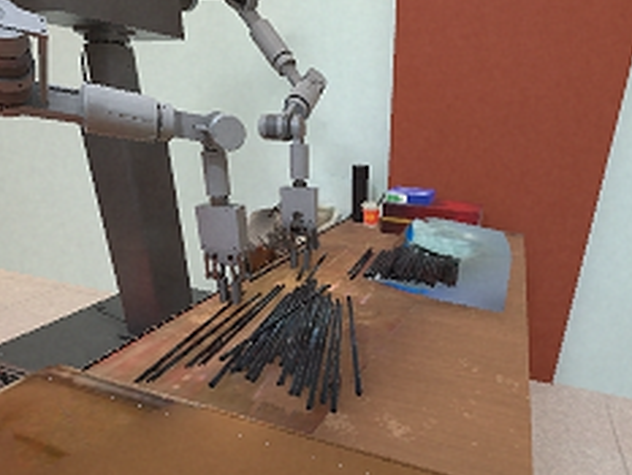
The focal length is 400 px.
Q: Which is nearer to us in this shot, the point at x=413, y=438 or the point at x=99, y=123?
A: the point at x=413, y=438
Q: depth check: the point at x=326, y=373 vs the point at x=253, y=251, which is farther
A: the point at x=253, y=251
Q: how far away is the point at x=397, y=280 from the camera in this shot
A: around 101.5cm
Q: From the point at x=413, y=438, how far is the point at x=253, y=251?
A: around 115.5cm
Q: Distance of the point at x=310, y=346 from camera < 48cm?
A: no
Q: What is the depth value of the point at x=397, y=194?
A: around 144.5cm
